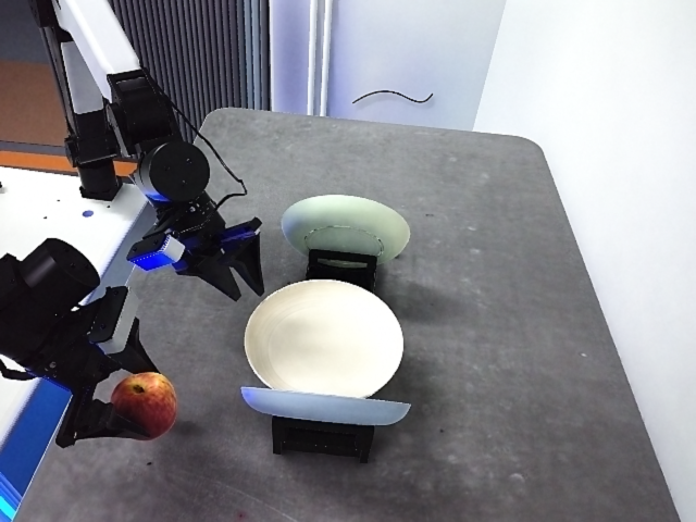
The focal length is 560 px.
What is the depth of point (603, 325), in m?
0.890
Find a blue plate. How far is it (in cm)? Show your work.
Location: (358, 407)
Opposite edges: (244, 399), (404, 415)
Size in the image = √((404 - 244)² + (415 - 399)²) = 161 px
True size ≈ 17.4 cm
Distance from the camera = focal length × true size / size in the image = 560 × 17.4 / 161 = 60.5 cm
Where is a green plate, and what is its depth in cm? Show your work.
Location: (318, 218)
Opposite edges: (281, 221), (409, 235)
Size in the image = √((409 - 281)² + (235 - 221)²) = 129 px
True size ≈ 19.0 cm
Distance from the camera = focal length × true size / size in the image = 560 × 19.0 / 129 = 82.5 cm
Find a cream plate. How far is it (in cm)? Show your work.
Location: (333, 357)
Opposite edges: (245, 328), (403, 344)
Size in the image = √((403 - 245)² + (344 - 328)²) = 159 px
True size ≈ 20.0 cm
Distance from the camera = focal length × true size / size in the image = 560 × 20.0 / 159 = 70.4 cm
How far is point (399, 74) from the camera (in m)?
1.918
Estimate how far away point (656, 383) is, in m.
0.752
